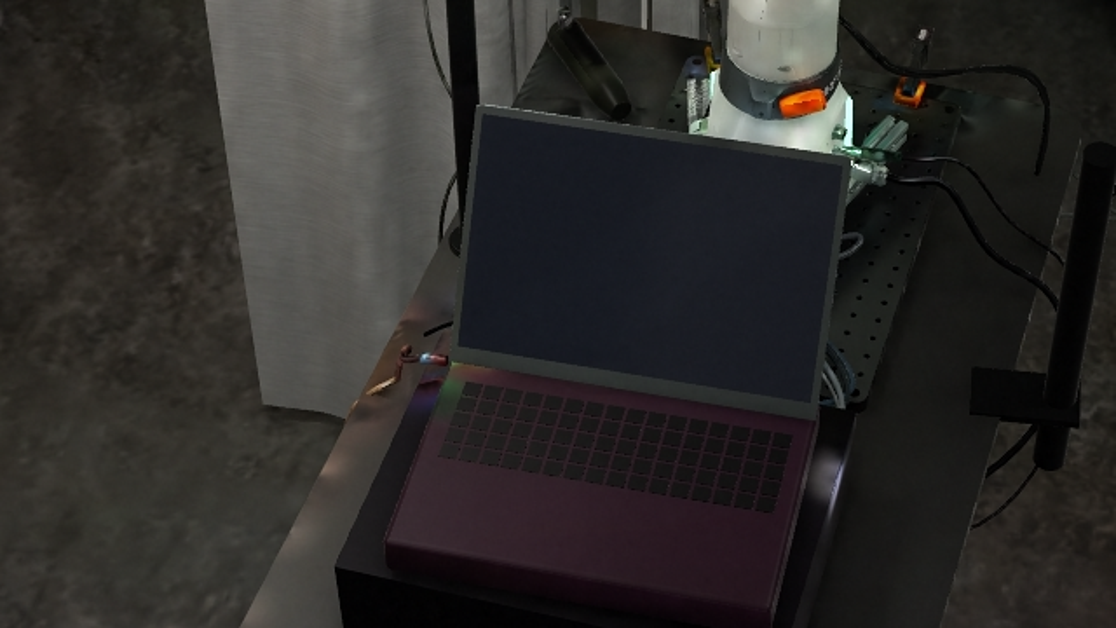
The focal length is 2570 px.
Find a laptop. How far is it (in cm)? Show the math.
Location: (684, 382)
Endpoints: (579, 603), (664, 129)
Apparent span = √((664 - 579)² + (603 - 129)²) = 482 px
True span ≈ 42.5 cm
Depth = focal length · true span / apparent span = 2570 · 42.5 / 482 = 226.6 cm
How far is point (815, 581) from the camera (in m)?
2.29
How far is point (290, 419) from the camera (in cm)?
377.2
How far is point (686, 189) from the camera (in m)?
2.27
